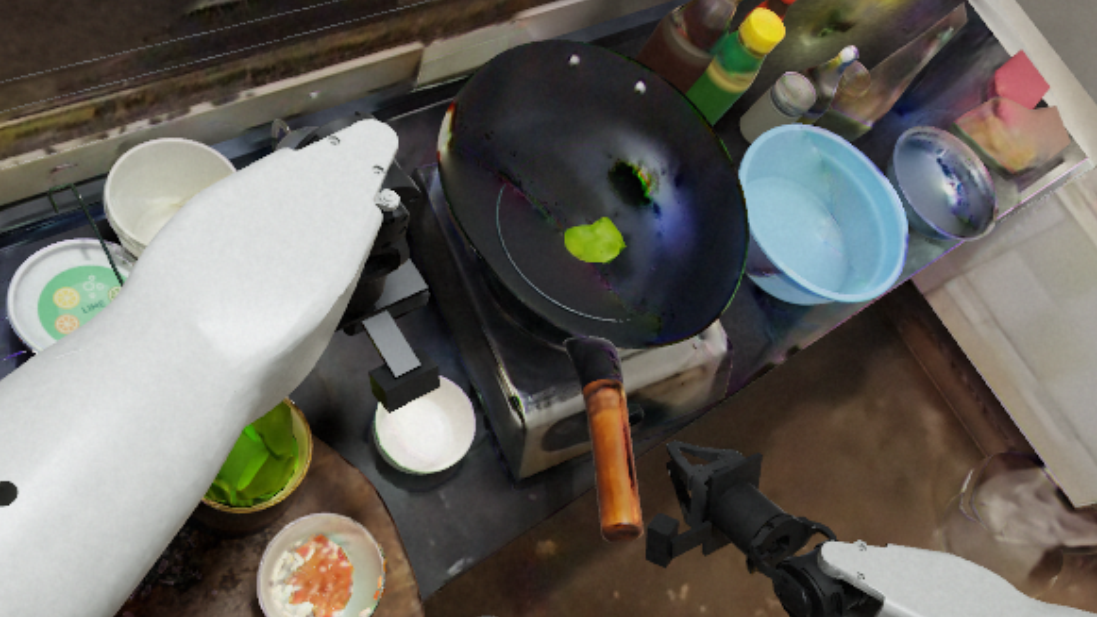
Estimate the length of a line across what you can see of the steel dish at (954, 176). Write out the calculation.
True size ≈ 21.3 cm
Edge pixels: (915, 126), (968, 241)
Size in pixels = sqrt((968 - 915)^2 + (241 - 126)^2) = 127 px
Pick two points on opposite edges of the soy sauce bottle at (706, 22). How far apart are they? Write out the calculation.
True size ≈ 7.3 cm
Edge pixels: (681, 5), (726, 36)
Size in pixels = sqrt((726 - 681)^2 + (36 - 5)^2) = 55 px
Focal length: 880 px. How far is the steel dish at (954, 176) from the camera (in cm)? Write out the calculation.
Depth = focal length * true size / size in pixels = 880 * 21.3 / 127 = 147.6 cm
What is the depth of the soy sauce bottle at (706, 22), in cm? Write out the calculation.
Depth = focal length * true size / size in pixels = 880 * 7.3 / 55 = 116.8 cm
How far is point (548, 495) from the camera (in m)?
1.026
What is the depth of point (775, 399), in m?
2.137
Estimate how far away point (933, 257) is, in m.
1.440
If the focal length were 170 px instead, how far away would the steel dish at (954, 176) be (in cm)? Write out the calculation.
Depth = focal length * true size / size in pixels = 170 * 21.3 / 127 = 28.5 cm
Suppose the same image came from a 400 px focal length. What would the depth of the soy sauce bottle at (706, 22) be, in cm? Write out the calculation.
Depth = focal length * true size / size in pixels = 400 * 7.3 / 55 = 53.1 cm
